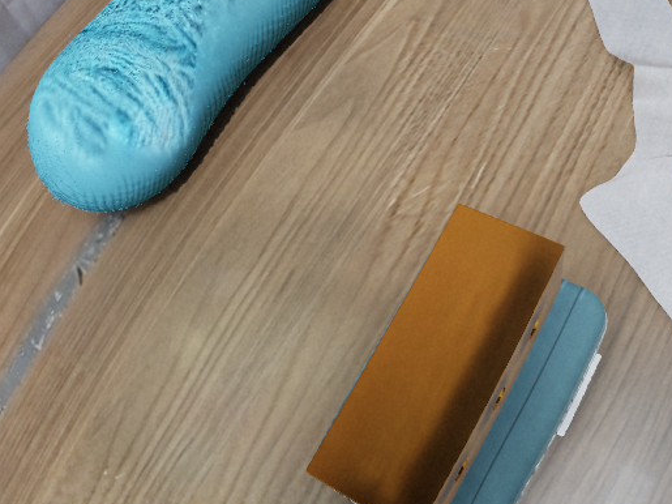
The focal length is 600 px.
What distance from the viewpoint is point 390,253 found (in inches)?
11.71

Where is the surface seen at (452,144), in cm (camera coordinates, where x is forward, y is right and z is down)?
(31.4, 6.2, -5.8)

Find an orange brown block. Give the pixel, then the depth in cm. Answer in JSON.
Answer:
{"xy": [463, 350], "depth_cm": 18.1}

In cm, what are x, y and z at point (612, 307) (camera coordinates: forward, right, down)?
(25.1, 12.5, 2.6)

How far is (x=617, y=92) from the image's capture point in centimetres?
29.7

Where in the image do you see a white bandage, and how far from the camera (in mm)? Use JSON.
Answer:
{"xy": [654, 37], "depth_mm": 301}

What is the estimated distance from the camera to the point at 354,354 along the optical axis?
0.28m

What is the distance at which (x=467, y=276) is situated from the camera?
0.627 feet

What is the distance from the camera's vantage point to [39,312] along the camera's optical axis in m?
0.36

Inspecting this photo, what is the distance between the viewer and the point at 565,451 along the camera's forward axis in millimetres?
232

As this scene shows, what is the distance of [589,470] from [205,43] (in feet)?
0.96

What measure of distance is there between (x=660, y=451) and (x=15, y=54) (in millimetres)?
615

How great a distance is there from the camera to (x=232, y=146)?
1.184 feet

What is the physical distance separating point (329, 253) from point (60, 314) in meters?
0.18

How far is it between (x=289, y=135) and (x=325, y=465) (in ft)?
0.72

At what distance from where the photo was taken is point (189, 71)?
0.32 m

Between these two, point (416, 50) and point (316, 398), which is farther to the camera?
point (416, 50)
